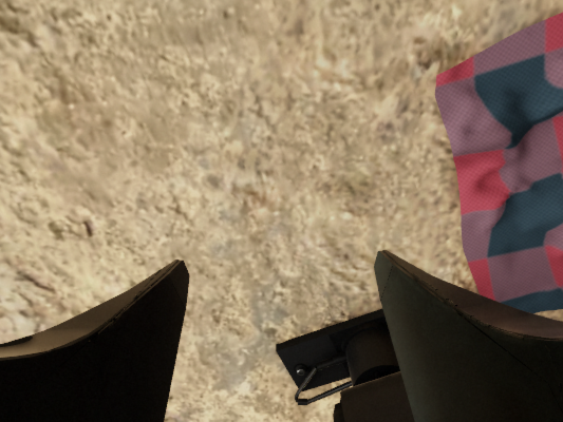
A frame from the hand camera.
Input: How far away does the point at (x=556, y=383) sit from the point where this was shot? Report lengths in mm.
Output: Roughly 57 mm from the viewpoint.
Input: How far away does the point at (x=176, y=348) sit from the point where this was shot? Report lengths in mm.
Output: Roughly 135 mm from the viewpoint.
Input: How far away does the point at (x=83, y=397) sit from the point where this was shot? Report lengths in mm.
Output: Roughly 77 mm from the viewpoint.
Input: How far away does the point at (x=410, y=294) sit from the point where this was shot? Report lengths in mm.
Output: Roughly 113 mm from the viewpoint.
